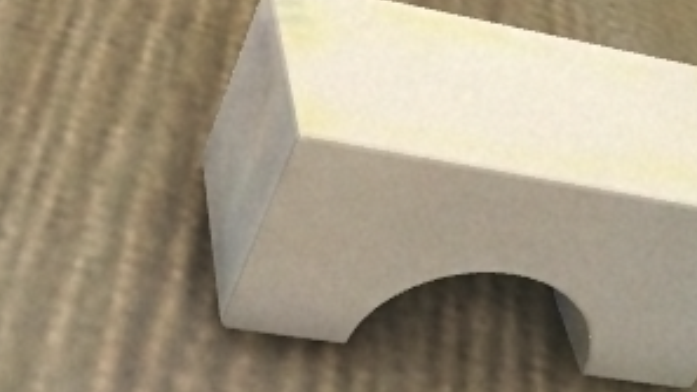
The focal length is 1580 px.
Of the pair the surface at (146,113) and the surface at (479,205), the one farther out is the surface at (146,113).
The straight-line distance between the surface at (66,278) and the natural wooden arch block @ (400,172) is 4.0 cm.
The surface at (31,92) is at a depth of 20.0 cm.
